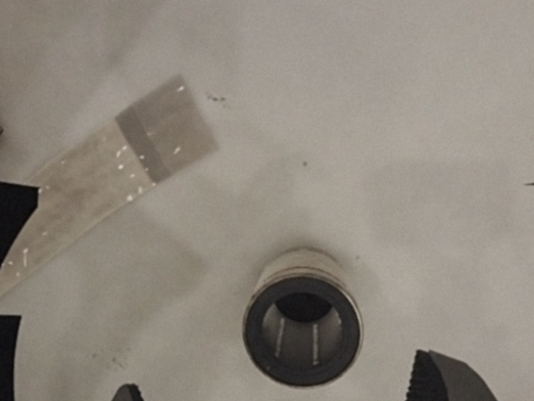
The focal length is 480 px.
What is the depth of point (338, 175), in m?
0.264
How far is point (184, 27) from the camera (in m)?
0.261
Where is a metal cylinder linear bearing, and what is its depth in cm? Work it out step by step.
Pixel: (303, 268)
Endpoints: (243, 338), (356, 300)
Apparent size = √((356 − 243)² + (338 − 300)²) = 119 px
Actual size ≈ 5.1 cm
Distance = focal length × actual size / apparent size = 480 × 5.1 / 119 = 20.6 cm
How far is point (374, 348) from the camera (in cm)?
27.5
